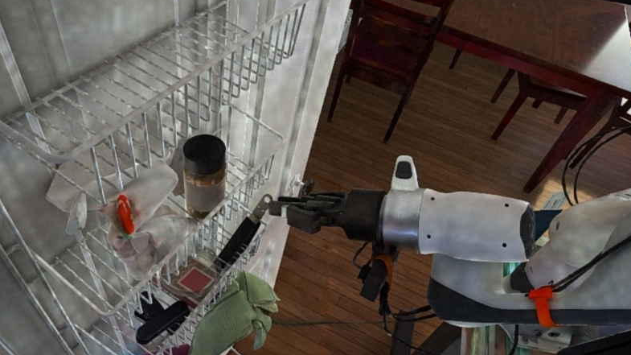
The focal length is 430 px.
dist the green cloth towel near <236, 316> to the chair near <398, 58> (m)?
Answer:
Around 1.90 m.
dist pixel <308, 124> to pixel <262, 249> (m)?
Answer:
Around 0.44 m.
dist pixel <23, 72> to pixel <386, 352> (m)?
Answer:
Around 1.72 m.
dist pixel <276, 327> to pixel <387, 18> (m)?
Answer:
Around 1.55 m.
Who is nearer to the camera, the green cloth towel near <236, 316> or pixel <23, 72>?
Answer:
Pixel <23, 72> is closer to the camera.
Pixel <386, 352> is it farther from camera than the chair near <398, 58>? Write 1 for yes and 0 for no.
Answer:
0
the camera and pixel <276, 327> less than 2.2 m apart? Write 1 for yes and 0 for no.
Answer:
1
